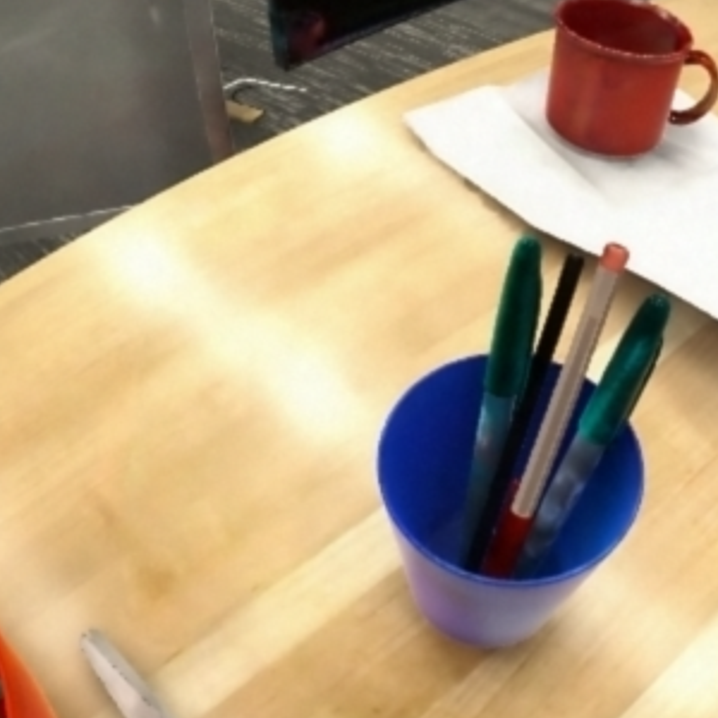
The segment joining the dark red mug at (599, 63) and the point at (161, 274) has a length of 277 millimeters.
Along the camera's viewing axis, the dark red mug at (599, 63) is 406 millimeters out.
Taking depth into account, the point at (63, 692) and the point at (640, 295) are 340 millimeters apart.
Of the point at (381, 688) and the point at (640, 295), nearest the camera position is the point at (381, 688).
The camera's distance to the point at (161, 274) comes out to 413 millimeters.
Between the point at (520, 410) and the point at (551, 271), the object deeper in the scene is the point at (551, 271).
